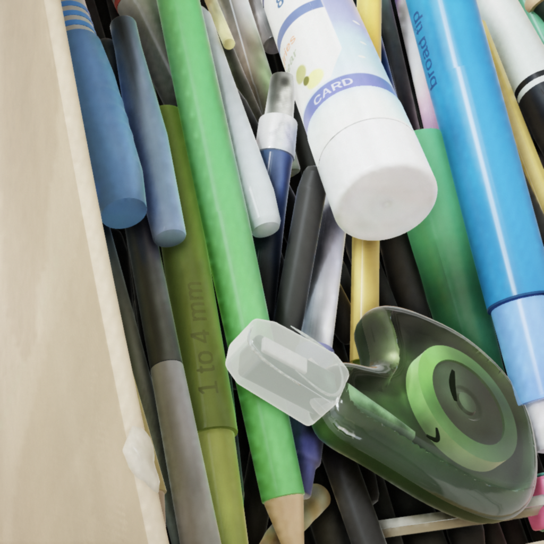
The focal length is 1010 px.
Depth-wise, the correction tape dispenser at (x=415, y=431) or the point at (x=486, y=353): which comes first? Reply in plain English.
Closer: the correction tape dispenser at (x=415, y=431)
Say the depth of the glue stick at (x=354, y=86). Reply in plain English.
Its depth is about 0.231 m.
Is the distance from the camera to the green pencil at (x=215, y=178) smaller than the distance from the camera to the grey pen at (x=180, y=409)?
no
